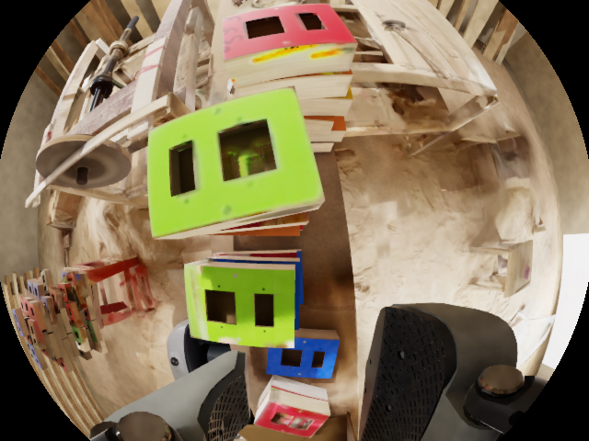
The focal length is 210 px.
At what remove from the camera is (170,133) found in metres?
0.117

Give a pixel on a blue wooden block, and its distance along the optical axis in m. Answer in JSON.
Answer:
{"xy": [292, 362], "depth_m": 0.314}

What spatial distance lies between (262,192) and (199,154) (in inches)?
1.93

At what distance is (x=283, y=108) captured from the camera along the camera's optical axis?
0.117 meters

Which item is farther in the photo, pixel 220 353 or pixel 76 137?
pixel 220 353

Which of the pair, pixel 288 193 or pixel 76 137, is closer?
pixel 288 193

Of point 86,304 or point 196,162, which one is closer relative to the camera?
point 196,162

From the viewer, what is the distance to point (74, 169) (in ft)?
1.020

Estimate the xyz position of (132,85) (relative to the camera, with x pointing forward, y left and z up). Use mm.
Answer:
(288, 360, 299)

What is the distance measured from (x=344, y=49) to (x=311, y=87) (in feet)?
0.182

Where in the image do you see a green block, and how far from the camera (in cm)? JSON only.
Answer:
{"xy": [258, 161], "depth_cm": 15.0}

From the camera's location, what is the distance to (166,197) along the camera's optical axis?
11.4 centimetres

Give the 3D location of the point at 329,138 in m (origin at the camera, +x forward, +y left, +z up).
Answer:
(0.296, -0.054, 0.126)

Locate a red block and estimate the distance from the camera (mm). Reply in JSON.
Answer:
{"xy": [291, 410], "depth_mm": 239}

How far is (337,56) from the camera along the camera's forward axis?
0.138 m

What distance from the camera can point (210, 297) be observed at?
0.706 ft

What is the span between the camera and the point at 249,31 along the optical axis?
0.494 feet

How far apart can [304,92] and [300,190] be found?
135 millimetres

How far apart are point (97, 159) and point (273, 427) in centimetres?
69.7

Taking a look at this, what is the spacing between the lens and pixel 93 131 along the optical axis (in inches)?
11.17
